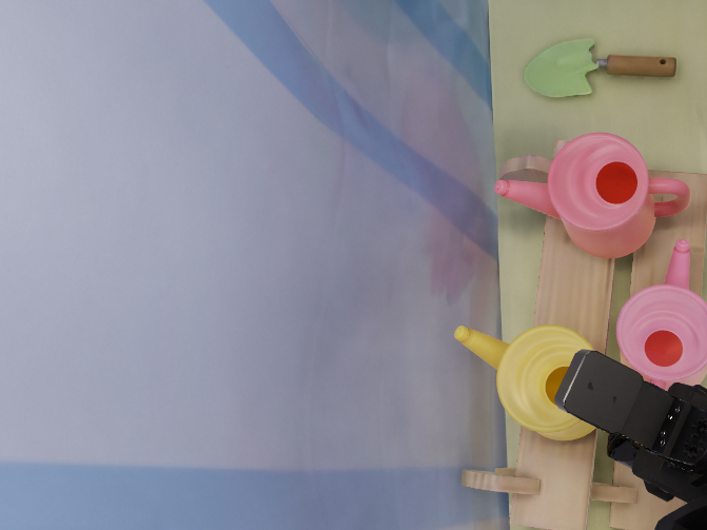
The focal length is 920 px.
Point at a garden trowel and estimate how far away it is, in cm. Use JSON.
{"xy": [570, 56], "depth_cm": 117.3}
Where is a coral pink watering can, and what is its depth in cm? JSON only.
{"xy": [601, 209], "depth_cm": 85.7}
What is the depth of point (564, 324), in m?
0.952
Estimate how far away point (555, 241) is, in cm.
97.5
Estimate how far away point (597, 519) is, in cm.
102.6
